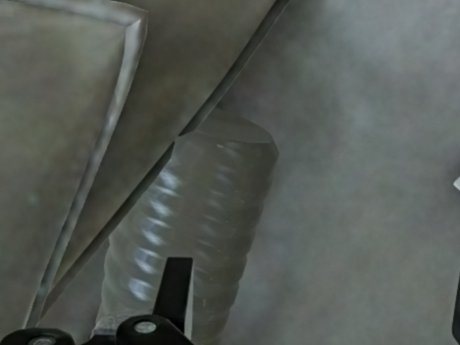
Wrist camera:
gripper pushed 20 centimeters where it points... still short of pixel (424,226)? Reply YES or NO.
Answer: NO
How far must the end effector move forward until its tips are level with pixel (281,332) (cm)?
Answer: 12.8 centimeters
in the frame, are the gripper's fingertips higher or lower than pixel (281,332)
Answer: higher
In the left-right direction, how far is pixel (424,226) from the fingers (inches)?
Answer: 3.1 inches right
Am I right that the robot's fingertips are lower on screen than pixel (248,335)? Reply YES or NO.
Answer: NO
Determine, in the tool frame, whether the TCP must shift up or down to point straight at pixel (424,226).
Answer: down
